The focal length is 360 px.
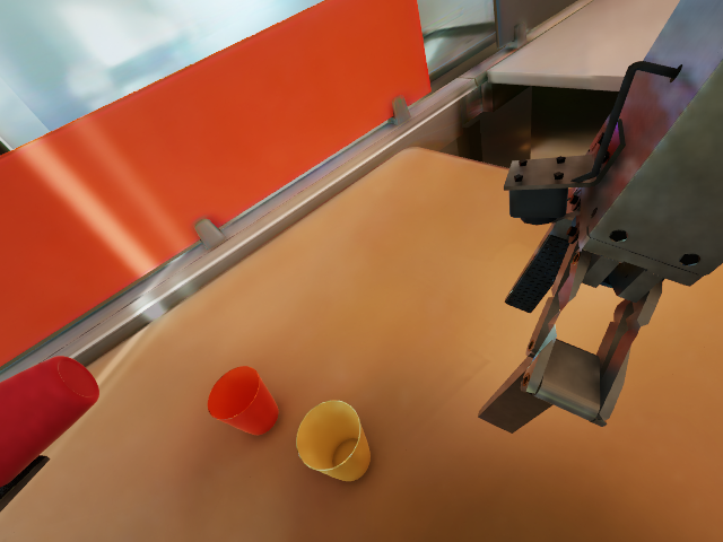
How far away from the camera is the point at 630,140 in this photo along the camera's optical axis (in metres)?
0.130

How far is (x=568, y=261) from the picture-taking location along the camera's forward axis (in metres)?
0.157

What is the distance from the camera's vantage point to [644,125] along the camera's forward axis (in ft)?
0.403

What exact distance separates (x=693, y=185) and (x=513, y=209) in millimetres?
67

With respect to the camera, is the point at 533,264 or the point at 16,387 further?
the point at 16,387

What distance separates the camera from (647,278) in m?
0.135

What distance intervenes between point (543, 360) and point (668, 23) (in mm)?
144

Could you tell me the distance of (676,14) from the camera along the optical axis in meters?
0.138

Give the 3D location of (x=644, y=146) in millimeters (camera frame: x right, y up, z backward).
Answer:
(91, 40, -116)

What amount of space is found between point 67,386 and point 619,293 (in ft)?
1.255

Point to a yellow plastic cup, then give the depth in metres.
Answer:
(334,438), 0.464 metres

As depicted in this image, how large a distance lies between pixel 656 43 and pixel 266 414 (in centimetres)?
52.1

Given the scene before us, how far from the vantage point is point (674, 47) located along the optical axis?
0.125m

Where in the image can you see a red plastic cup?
(255,409)

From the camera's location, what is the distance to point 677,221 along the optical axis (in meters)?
0.118

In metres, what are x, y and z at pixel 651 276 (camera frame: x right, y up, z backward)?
(0.108, -0.002, -0.134)

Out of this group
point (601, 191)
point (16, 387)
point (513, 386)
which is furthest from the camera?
point (16, 387)

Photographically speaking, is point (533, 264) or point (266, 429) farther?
point (266, 429)

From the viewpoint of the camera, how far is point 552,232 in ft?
0.765
